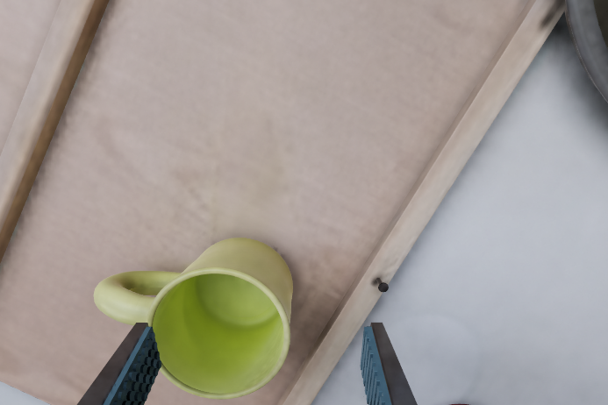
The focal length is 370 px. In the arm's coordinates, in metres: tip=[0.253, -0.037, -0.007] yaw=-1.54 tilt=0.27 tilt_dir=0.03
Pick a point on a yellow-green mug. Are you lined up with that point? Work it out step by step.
Yellow-green mug: at (247, 313)
Where the gripper would land: (270, 293)
Gap right in the picture ≈ -0.024 m
Gap up in the picture ≈ -0.045 m
Picture right, in the arm's axes = (cos(yaw), sin(yaw)) = (cos(-1.54), sin(-1.54)) = (0.031, -1.000)
Picture up, in the arm's axes = (-sin(yaw), cos(yaw)) = (1.000, 0.031)
Move = gap right · picture right + gap up · picture up = -0.024 · (0.031, -1.000) + (-0.045) · (1.000, 0.031) = (-0.046, 0.023) m
New position = tip + move = (0.253, -0.037) + (-0.046, 0.023) = (0.207, -0.014) m
Distance to move = √((-0.046)² + 0.023²) = 0.051 m
Lined up (within 0.02 m)? 0.051 ≥ 0.02, so no
